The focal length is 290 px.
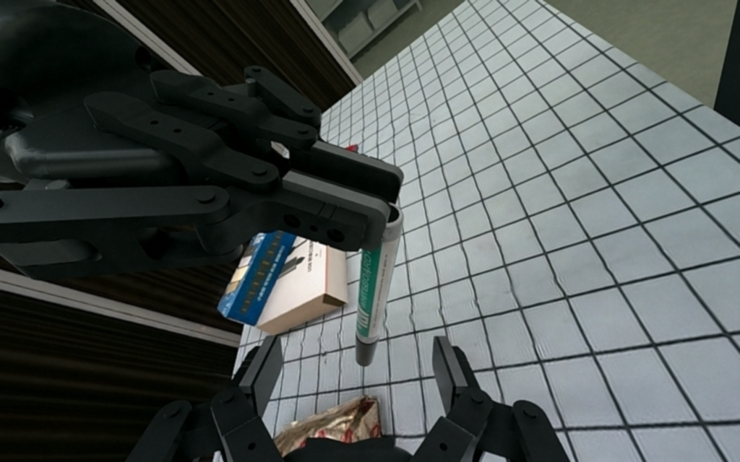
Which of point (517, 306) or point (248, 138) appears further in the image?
point (517, 306)

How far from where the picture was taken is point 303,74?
1.241 m

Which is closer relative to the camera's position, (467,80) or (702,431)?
(702,431)

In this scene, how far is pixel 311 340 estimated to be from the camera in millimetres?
426

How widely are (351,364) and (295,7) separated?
4.412 feet

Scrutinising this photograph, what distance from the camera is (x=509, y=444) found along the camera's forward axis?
110 millimetres

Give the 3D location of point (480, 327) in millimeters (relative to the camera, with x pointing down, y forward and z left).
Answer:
(98, 291, -112)

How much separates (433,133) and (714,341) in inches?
15.73

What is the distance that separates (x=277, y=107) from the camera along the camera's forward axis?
13.8 centimetres

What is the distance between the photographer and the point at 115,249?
0.082 m

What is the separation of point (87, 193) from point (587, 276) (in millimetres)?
328

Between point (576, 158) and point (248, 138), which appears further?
point (576, 158)

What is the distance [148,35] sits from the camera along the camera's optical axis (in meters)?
0.925

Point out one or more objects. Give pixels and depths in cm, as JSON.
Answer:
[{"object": "marker", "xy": [373, 296], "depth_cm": 14.0}, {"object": "white cardboard box", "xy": [322, 291], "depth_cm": 39.5}, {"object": "blue long box", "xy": [259, 255], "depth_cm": 46.9}, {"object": "cylinder", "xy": [366, 358], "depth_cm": 20.0}]

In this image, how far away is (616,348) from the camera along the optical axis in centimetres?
22.2

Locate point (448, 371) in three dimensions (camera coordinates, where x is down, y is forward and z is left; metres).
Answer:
(0.064, 0.131, -0.036)

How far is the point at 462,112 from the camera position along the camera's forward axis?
472mm

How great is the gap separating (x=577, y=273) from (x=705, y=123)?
0.178 meters
